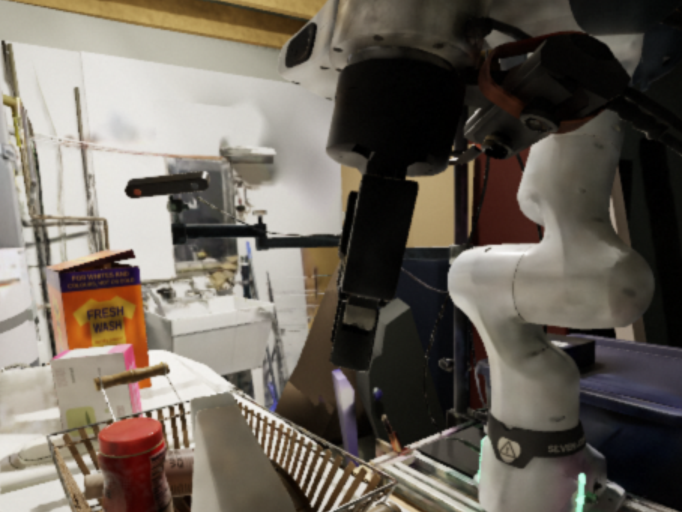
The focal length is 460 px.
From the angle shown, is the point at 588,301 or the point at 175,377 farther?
the point at 175,377

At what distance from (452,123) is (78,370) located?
65.1cm

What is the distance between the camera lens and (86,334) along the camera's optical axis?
0.847 metres

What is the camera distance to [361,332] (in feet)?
0.849

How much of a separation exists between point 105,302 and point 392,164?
32.12 inches

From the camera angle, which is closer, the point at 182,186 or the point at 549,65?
the point at 549,65

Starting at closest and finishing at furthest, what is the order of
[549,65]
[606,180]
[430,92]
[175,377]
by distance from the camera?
[549,65] < [430,92] < [606,180] < [175,377]

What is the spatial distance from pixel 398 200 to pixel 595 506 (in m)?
0.685

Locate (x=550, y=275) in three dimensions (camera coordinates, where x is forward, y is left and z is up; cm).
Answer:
(60.8, -25.1, -3.1)

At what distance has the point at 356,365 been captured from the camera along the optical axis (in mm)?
256

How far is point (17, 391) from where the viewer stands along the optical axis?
898 millimetres

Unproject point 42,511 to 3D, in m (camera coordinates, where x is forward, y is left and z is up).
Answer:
(0.479, 0.368, -0.315)

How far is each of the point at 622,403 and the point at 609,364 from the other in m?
0.262

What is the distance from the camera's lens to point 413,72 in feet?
0.845

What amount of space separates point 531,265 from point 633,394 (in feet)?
1.358

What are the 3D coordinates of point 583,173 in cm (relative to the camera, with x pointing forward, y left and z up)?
(65.7, -30.2, 9.8)

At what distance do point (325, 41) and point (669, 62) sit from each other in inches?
20.77

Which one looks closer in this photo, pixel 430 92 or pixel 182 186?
pixel 430 92

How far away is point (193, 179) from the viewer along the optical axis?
2.923 ft

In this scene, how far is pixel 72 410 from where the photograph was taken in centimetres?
64.2

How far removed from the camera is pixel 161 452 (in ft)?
1.386

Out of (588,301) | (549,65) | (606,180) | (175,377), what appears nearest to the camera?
(549,65)

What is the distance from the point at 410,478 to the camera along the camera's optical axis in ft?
2.546
